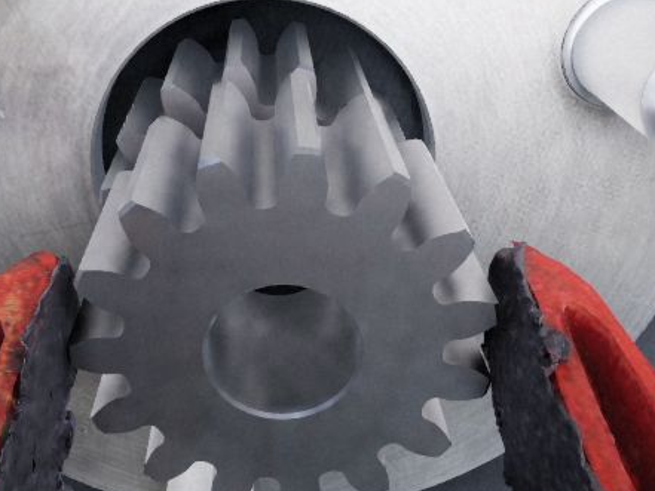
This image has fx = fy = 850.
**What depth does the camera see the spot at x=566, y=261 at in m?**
about 0.14m

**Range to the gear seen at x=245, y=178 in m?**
about 0.08m

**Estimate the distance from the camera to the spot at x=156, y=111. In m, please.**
about 0.11m

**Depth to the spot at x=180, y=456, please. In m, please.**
about 0.09m

